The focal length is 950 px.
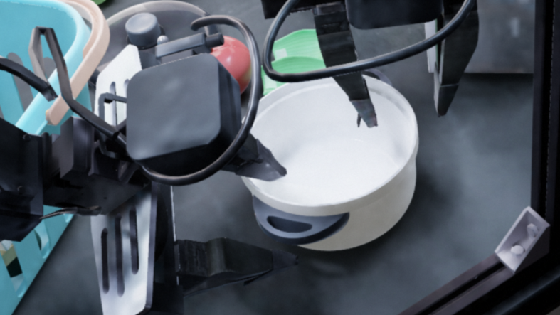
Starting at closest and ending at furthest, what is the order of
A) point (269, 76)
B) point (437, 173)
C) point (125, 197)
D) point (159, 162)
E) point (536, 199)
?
point (159, 162), point (269, 76), point (125, 197), point (536, 199), point (437, 173)

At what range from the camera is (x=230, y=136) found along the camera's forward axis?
1.375ft

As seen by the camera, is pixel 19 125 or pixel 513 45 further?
pixel 513 45

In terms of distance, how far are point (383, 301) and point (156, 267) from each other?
0.520 feet

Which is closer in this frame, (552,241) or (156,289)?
(156,289)

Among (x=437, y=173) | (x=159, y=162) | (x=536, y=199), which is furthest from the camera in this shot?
(x=437, y=173)

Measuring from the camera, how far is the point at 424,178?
0.634m

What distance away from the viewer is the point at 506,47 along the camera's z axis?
2.172 ft

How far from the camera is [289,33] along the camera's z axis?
0.762 metres

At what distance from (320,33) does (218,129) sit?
161 millimetres

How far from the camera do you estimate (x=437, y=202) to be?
24.33 inches

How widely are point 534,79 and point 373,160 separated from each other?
7.42 inches

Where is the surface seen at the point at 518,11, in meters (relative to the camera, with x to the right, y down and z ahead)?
(0.161, -0.099, 0.638)

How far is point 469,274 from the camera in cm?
55.4

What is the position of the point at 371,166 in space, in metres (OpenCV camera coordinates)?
(0.062, 0.006, 0.645)

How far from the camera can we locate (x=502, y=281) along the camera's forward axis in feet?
1.792

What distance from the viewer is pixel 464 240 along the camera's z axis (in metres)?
0.593

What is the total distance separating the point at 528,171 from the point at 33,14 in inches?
13.51

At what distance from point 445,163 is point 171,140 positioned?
274 mm

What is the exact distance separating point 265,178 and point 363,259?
8.2 cm

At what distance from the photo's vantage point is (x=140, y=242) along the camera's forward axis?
0.469 meters

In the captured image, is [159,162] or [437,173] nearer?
[159,162]

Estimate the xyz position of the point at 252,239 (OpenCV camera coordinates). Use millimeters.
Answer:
(-18, 54, 624)
